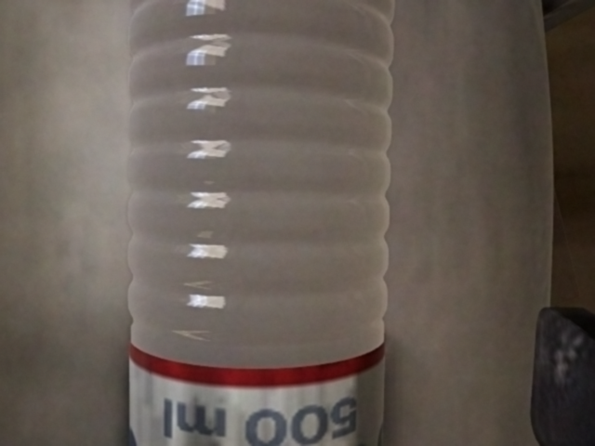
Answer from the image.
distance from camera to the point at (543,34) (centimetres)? 19.0 centimetres
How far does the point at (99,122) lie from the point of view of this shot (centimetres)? 13.1 centimetres
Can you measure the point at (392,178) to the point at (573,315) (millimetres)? 71 millimetres
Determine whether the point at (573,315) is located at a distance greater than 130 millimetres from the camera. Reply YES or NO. NO
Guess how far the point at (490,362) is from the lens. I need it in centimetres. 15.7 centimetres
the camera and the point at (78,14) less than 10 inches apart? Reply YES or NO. YES
